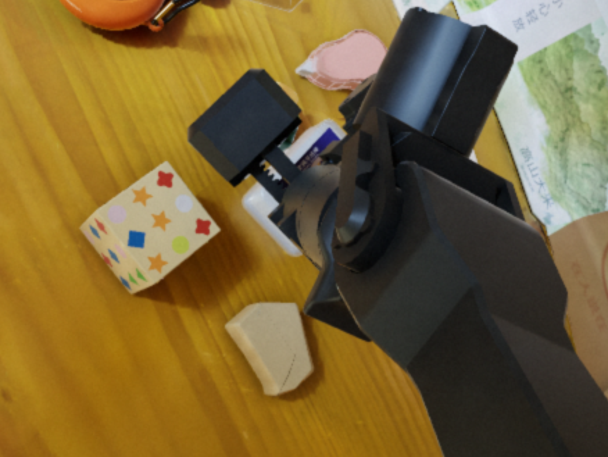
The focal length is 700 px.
- the spot at [601, 299]/the beige block at [271, 359] closer to camera: The beige block at [271, 359].
- straight-line distance the cube at [158, 209] to the beige block at [271, 359]: 13 cm.
- distance camera to the cube at [158, 209]: 43 cm.
- distance camera to the spot at [45, 64]: 47 cm.
